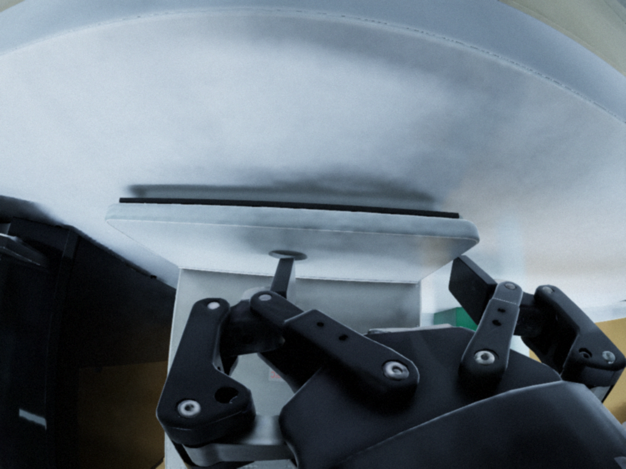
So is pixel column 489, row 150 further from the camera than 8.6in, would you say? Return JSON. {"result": false}
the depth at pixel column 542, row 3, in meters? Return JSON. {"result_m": 0.12}
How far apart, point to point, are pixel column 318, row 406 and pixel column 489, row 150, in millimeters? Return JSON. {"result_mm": 100}
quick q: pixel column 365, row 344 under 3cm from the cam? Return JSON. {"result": false}
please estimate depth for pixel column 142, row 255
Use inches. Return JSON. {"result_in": 11}
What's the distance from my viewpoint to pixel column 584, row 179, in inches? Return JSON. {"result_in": 4}
